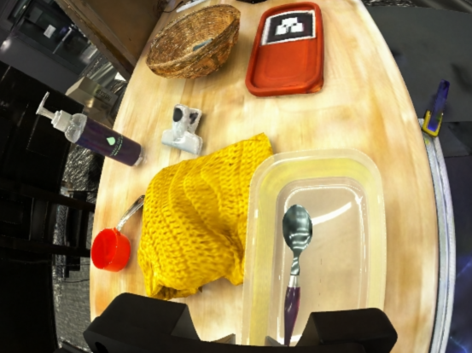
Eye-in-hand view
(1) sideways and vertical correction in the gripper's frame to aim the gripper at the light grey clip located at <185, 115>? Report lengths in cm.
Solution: left by 10.6 cm, up by 17.0 cm
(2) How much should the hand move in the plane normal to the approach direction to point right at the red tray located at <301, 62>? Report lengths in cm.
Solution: right by 6.3 cm, up by 25.2 cm
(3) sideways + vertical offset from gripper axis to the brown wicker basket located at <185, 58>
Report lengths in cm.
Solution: left by 10.7 cm, up by 26.0 cm
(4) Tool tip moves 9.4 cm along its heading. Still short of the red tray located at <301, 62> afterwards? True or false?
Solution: true
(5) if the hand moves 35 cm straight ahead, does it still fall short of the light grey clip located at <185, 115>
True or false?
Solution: false
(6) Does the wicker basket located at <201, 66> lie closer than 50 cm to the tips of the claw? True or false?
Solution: true
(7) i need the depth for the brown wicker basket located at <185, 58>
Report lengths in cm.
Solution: 27.8 cm
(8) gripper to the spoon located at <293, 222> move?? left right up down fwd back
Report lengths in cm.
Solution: right by 3.9 cm, up by 4.7 cm, forward by 11.2 cm
